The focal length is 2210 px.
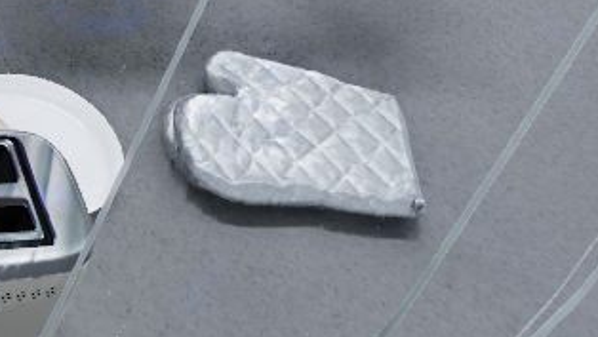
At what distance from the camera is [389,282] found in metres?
2.249

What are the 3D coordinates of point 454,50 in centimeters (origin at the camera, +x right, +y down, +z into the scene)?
(17.8, -13.5, 253.2)

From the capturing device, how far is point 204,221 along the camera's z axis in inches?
86.99

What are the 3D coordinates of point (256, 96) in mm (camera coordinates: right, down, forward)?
(-45, -75, 2295)

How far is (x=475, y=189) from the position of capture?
238.9cm

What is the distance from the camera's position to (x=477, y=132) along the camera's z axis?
2452 mm

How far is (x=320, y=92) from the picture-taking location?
2339 mm

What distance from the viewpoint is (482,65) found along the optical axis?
8.309ft

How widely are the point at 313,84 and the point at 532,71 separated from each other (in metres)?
0.336

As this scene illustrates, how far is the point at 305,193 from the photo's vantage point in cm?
224.0

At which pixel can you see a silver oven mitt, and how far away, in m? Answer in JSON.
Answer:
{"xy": [320, 143], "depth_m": 2.290}

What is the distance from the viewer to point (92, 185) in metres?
2.181
